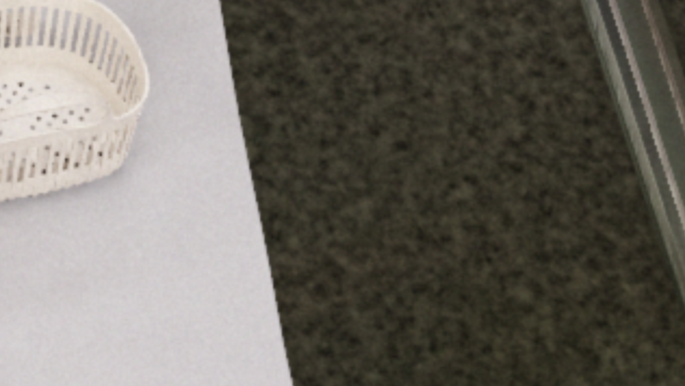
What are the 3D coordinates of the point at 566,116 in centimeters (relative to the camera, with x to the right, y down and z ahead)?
(26.3, -9.0, 228.4)

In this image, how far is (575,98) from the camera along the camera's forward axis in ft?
7.535

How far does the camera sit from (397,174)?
2.203 m

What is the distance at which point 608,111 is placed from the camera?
7.540 ft

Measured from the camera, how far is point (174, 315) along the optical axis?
1336 millimetres

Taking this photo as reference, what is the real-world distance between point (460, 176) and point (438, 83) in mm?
122

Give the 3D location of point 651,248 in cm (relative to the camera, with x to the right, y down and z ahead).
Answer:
(35.3, 6.4, 222.9)

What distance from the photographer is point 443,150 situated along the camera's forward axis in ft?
7.314

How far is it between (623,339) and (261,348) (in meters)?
0.912

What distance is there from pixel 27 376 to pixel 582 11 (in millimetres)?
1220

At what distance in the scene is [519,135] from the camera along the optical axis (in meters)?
2.259

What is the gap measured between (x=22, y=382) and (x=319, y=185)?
91.5 cm

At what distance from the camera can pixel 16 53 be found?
137.2 centimetres

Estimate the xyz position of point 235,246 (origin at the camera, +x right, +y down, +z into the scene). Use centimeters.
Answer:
(-7.6, 3.8, 137.0)

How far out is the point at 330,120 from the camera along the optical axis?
2.216 m

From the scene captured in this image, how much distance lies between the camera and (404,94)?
7.387 feet
